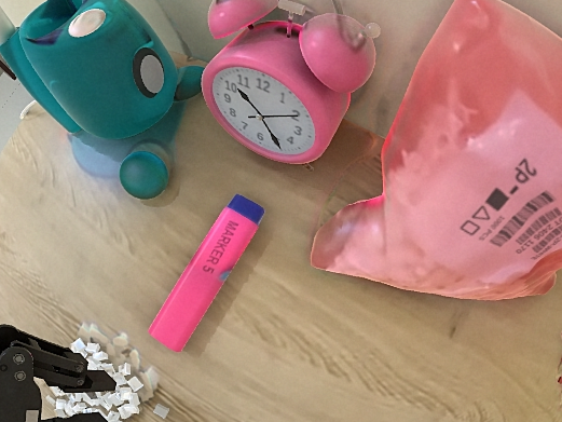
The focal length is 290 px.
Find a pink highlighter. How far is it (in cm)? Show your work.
Location: (205, 282)
Edge pixels: (189, 261), (223, 282)
Apparent size = √((223 − 189)² + (282 − 261)²) = 40 px
True size ≈ 2.5 cm
Depth = focal length × true size / apparent size = 290 × 2.5 / 40 = 18.1 cm
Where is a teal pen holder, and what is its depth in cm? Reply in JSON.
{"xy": [68, 70], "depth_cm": 15.1}
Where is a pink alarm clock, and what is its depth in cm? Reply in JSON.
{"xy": [244, 89], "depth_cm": 15.4}
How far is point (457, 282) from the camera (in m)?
0.13
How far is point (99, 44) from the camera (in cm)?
14.7
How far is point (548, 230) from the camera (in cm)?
8.9
